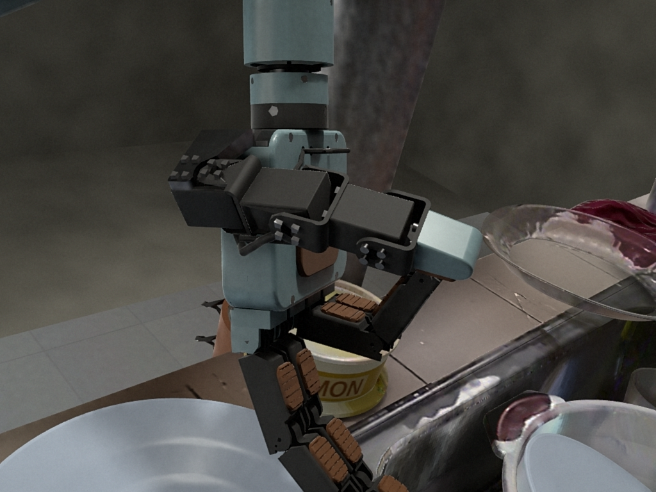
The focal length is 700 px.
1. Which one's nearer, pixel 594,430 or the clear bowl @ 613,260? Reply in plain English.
It's pixel 594,430.
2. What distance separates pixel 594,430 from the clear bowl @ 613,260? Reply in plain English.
Estimated: 13.9 inches.
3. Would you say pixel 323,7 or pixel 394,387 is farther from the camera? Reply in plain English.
That would be pixel 394,387.
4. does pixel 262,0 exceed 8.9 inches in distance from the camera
Yes
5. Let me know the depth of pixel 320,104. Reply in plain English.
Roughly 14.5 inches.
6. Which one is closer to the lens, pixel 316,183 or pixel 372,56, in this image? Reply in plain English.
The closer one is pixel 316,183.
